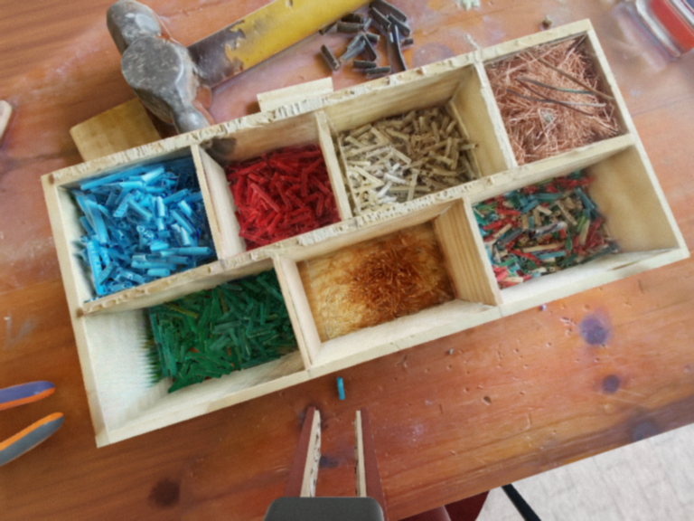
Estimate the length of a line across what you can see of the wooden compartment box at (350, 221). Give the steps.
Real size ≈ 31.2 cm
Opposite edges: (69, 311), (636, 130)
Size in the image = √((636 − 69)² + (311 − 130)²) = 595 px
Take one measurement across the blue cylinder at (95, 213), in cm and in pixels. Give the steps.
Real size ≈ 2.9 cm
Opposite edges: (88, 193), (106, 245)
Size in the image = √((106 − 88)² + (245 − 193)²) = 55 px
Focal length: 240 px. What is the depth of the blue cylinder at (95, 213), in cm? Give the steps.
Distance = focal length × real size ÷ size in the image = 240 × 2.9 ÷ 55 = 12.7 cm
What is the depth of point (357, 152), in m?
0.15
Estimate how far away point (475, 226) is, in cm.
12.7
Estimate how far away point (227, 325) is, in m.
0.16
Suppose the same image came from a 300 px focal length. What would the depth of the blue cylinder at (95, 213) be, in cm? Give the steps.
Distance = focal length × real size ÷ size in the image = 300 × 2.9 ÷ 55 = 15.8 cm
